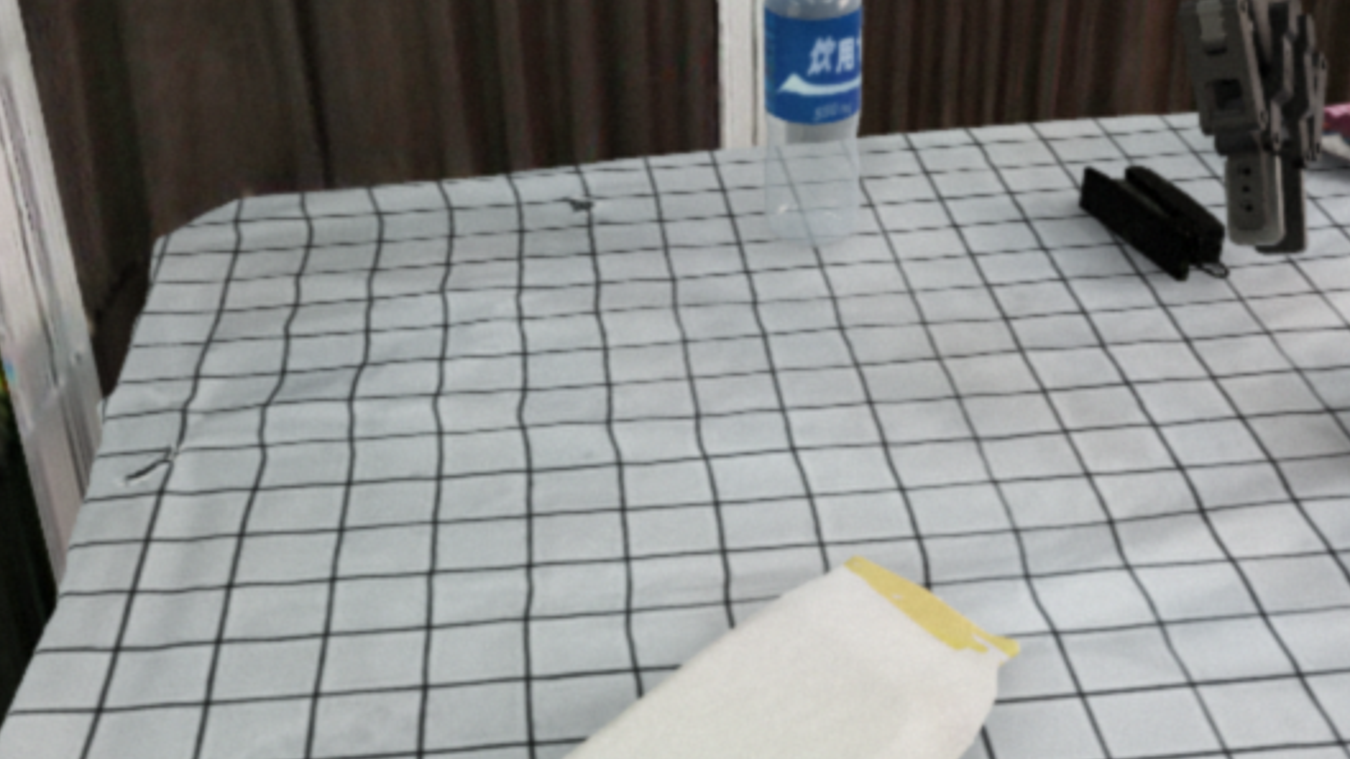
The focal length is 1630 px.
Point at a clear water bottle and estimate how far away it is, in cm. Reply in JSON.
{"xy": [806, 187], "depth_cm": 103.6}
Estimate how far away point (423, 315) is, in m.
1.014
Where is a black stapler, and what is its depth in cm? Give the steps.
Position in the image: (1146, 218)
Endpoints: (1088, 166), (1229, 274)
Size in the image = √((1229 - 1088)² + (274 - 166)²) = 178 px
Actual size ≈ 11.9 cm
Depth = focal length · actual size / size in the image = 1630 · 11.9 / 178 = 109.0 cm
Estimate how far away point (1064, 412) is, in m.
0.887
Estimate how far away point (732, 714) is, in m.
0.634
